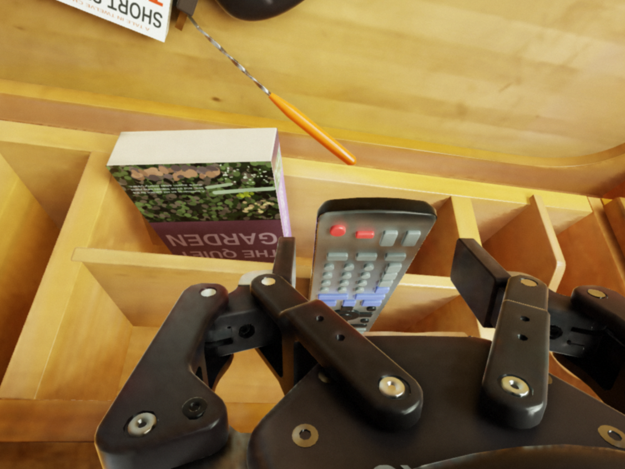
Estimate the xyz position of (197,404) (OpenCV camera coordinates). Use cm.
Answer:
(-2.3, 3.5, 7.6)

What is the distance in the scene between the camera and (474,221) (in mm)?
296

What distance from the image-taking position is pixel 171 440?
2.70 inches

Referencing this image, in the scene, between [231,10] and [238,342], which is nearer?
[238,342]

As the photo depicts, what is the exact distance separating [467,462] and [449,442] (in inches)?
1.28

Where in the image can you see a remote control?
(366, 277)

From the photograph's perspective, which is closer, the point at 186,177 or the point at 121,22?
the point at 186,177

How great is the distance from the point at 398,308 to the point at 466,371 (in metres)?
0.213

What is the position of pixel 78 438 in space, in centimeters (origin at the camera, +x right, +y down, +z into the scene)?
(-11.4, 10.0, 18.0)

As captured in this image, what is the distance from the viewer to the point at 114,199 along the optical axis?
26.1 cm

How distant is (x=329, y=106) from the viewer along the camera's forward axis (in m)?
0.425

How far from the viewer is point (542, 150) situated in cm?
48.7

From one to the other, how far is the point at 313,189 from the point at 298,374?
0.208 metres

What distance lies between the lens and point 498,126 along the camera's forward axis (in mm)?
451

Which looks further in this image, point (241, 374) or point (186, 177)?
point (241, 374)

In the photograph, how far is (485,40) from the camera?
0.356 meters

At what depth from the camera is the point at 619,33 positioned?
1.145 ft

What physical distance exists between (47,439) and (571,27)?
494 millimetres
